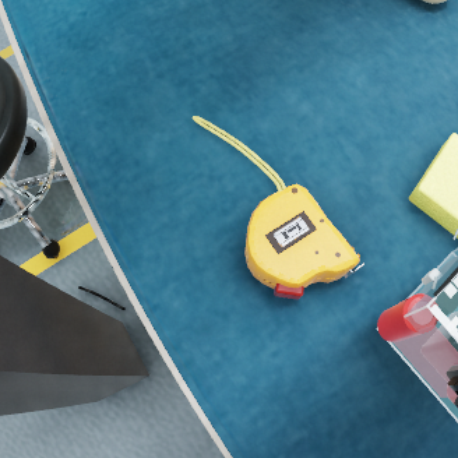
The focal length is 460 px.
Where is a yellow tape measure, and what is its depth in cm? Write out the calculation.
Pixel: (281, 228)
Opposite edges: (258, 205), (319, 282)
Size in pixels = √((319 - 258)² + (282 - 205)²) = 98 px
Real size ≈ 7.2 cm
Distance = focal length × real size / size in pixels = 460 × 7.2 / 98 = 33.8 cm
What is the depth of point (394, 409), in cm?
30.5
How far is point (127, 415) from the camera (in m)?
0.937
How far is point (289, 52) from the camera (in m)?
0.425
